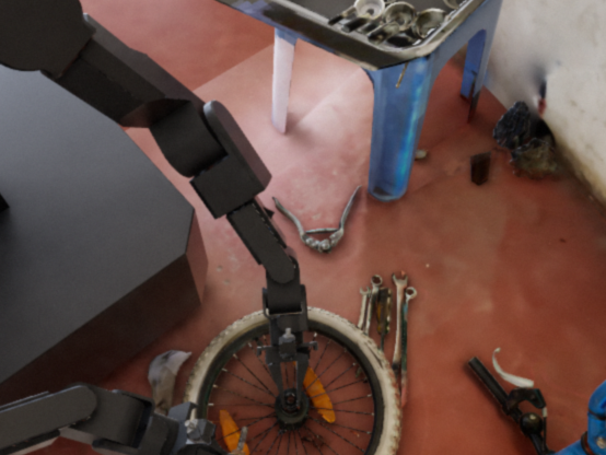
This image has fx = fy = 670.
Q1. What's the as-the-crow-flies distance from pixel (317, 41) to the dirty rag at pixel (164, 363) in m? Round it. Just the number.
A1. 0.6

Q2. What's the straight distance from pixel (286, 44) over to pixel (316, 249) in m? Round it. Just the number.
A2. 0.4

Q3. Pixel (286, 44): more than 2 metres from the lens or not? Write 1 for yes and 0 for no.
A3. 0

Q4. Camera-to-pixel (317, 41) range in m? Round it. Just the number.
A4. 1.0

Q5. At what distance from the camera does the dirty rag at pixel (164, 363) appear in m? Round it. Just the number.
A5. 1.2

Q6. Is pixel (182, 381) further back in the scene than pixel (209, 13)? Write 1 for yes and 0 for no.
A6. 0

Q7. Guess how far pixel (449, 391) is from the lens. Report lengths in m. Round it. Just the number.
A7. 1.2

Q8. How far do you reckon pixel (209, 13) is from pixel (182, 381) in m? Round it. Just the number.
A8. 1.0

